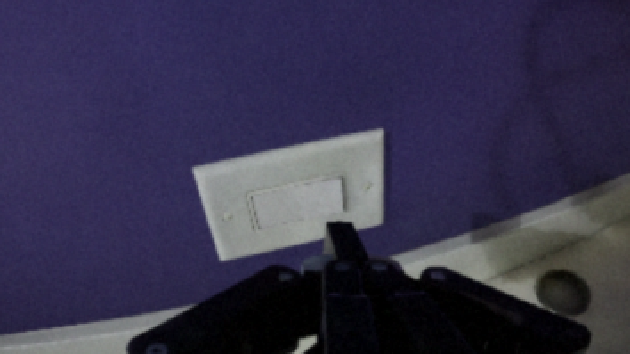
Question: Homework: in the wrist camera image, how far above or below the gripper axis is the white light switch seen at (330,157)?
Answer: Go 15 millimetres up.

Question: Tell me how much farther the gripper must advance to line up with the white light switch seen at (330,157).
Answer: The white light switch seen at (330,157): 94 millimetres.

Question: Camera view: pixel (230,50) left or right of the gripper?
Answer: It's left for pixel (230,50).

Question: Relative to my gripper, is pixel (356,180) on the left or the right?
Answer: Looks like right.

